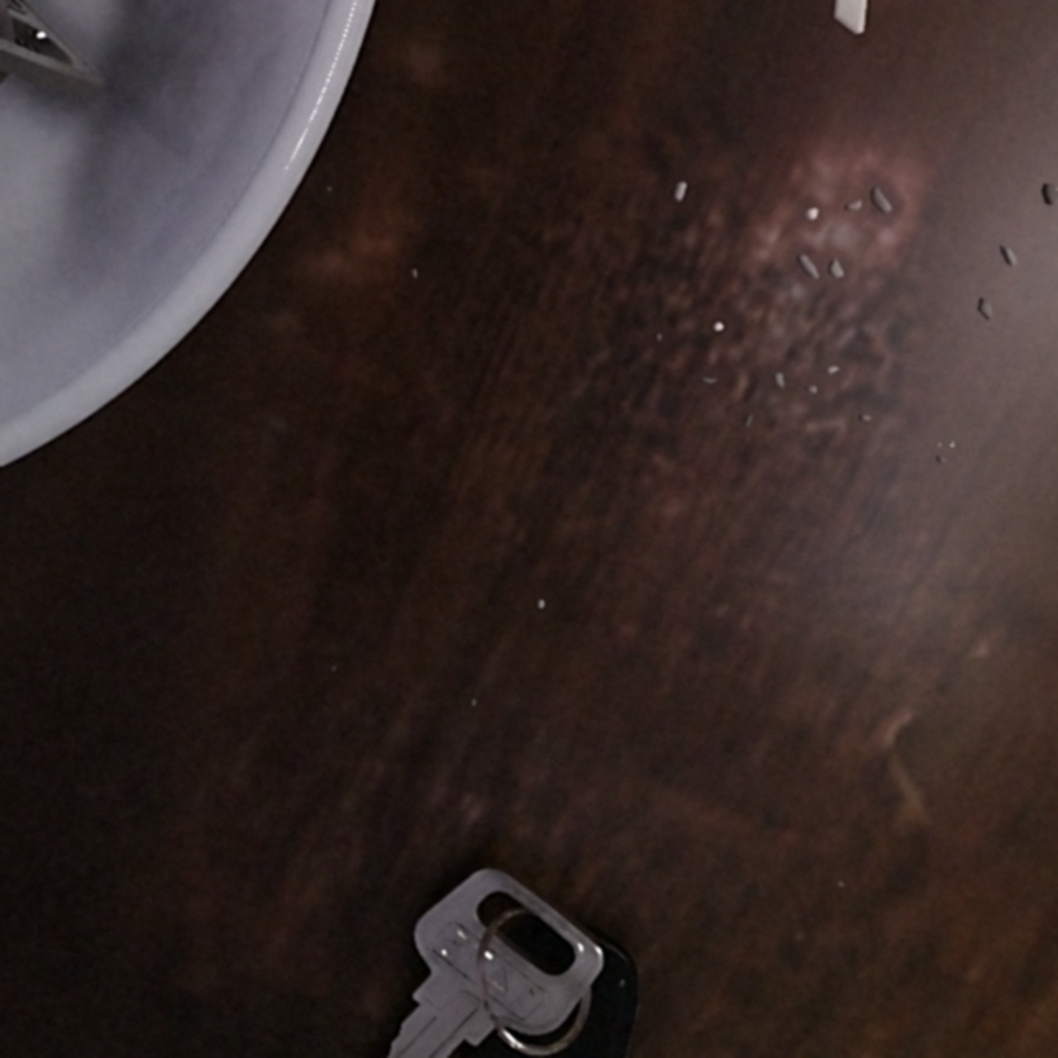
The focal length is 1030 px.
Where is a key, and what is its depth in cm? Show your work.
Position in the image: (519, 1015)
Edge pixels: (425, 959), (633, 959)
Span in pixels = 633 - 425 = 208 px
True span ≈ 2.9 cm
Depth = focal length · true span / span in pixels = 1030 · 2.9 / 208 = 14.4 cm
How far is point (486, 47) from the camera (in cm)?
11.6
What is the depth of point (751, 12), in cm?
11.7
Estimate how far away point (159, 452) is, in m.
0.127
